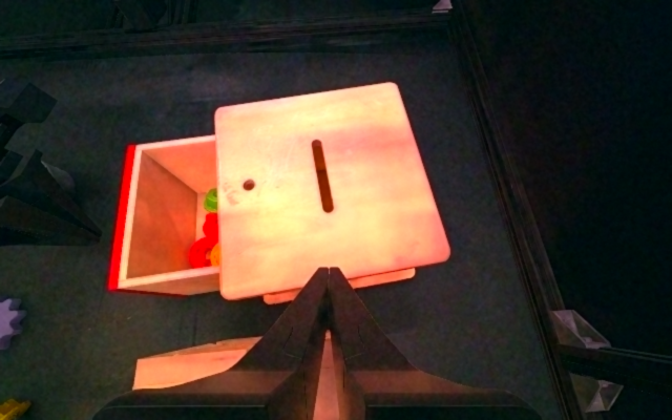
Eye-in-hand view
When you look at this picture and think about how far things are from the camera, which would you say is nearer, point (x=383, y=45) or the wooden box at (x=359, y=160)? wooden box at (x=359, y=160)
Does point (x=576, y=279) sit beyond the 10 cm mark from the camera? yes
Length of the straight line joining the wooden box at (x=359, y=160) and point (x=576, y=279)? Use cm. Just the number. 22.2
